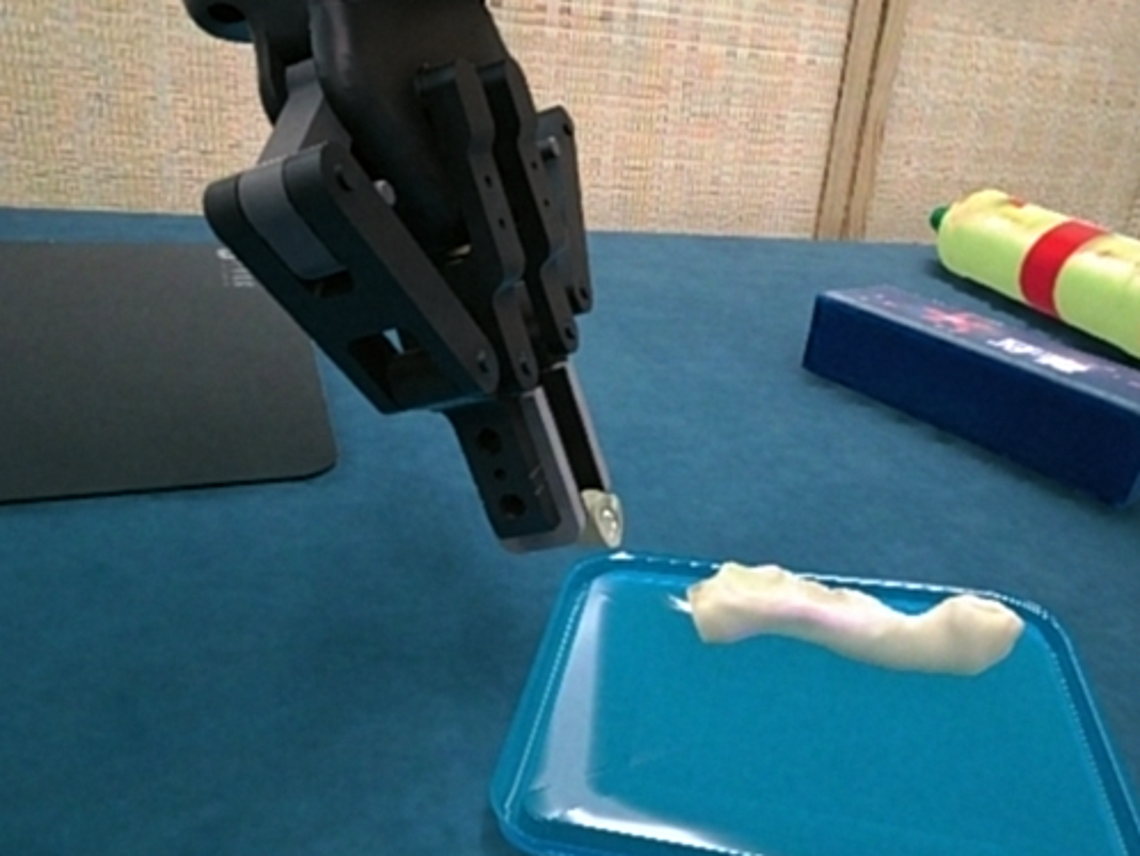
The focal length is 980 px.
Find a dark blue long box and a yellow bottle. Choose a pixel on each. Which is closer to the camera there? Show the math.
Dark blue long box: pixel (994, 371), depth ≈ 39.7 cm
Yellow bottle: pixel (1058, 275), depth ≈ 57.7 cm
Depths: 39.7 < 57.7
Answer: dark blue long box
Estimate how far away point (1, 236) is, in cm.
52.6
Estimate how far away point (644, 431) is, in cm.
38.8
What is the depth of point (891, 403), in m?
0.44
